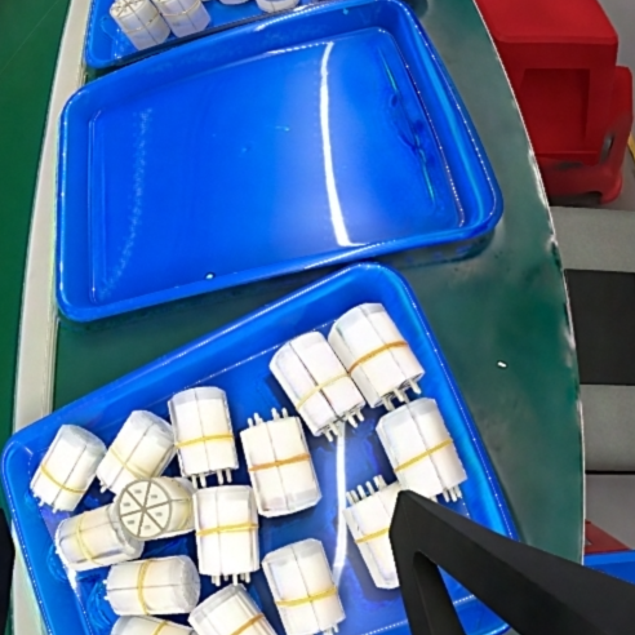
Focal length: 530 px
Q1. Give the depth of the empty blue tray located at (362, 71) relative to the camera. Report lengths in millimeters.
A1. roughly 423 mm

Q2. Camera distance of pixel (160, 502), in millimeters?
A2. roughly 291 mm

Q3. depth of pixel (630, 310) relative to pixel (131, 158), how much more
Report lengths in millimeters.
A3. roughly 399 mm

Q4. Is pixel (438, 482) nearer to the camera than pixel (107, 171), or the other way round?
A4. pixel (438, 482)

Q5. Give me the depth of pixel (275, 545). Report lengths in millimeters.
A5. roughly 324 mm

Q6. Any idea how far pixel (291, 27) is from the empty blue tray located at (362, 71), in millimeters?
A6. roughly 76 mm

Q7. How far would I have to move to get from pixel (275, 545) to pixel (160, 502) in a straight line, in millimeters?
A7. roughly 85 mm

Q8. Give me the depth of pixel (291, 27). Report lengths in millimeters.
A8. roughly 431 mm

